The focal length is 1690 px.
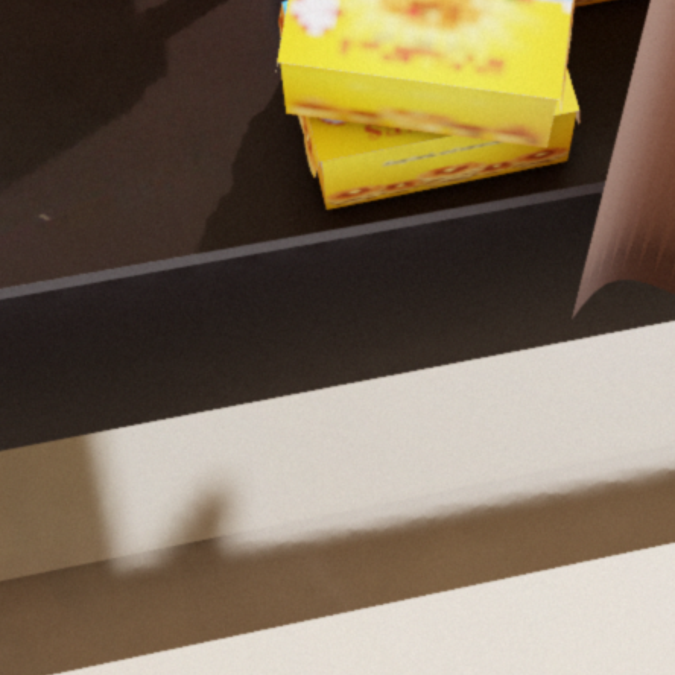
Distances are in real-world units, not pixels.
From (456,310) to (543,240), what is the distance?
120mm

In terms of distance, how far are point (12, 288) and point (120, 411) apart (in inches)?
12.23

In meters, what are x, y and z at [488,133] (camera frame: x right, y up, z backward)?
(0.091, 0.123, -1.007)

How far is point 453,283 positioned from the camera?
1250 mm

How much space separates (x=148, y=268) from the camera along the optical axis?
1.076m

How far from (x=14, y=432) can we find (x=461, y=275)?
0.384m

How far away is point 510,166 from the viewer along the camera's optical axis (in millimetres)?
1075

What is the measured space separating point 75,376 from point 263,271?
0.196 meters

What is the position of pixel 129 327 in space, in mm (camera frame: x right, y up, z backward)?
(-146, 8, -1214)

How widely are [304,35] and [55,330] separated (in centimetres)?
33.4

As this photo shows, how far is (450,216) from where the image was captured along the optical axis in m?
1.087

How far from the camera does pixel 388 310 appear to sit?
4.184 ft

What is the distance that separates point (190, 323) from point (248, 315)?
4.2cm

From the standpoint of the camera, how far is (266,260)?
1.152 meters

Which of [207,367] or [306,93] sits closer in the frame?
[306,93]

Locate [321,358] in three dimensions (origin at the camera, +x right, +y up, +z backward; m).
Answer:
(-0.012, -0.016, -1.339)

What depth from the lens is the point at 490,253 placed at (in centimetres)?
121.0

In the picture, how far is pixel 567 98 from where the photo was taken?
1.027 metres

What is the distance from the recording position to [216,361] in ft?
4.276
